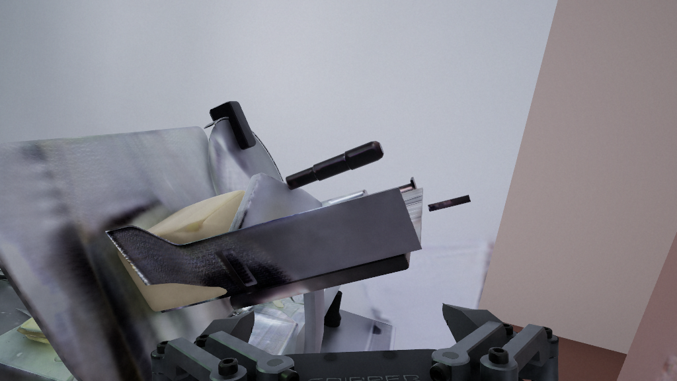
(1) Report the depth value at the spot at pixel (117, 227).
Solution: 38.6 centimeters
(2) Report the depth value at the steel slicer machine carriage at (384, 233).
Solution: 31.8 centimeters
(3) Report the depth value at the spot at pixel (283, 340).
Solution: 47.8 centimeters
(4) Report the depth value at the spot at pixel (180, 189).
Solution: 50.2 centimeters
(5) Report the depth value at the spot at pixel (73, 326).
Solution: 31.1 centimeters
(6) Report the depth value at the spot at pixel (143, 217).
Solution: 42.4 centimeters
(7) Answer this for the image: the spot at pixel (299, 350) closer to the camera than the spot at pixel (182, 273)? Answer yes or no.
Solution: No
